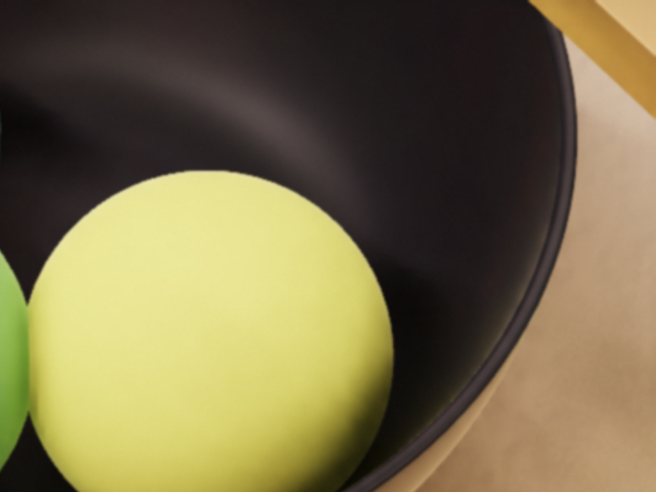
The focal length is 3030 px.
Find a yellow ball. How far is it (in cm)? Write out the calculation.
Position in the image: (216, 378)
Opposite edges: (29, 356), (392, 356)
Size in pixels = 392 - 29 = 363 px
Physical size ≈ 5.7 cm
Depth = focal length × physical size / size in pixels = 3030 × 5.7 / 363 = 47.6 cm
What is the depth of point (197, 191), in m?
0.47
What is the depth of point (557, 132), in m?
0.47
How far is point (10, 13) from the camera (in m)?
0.55
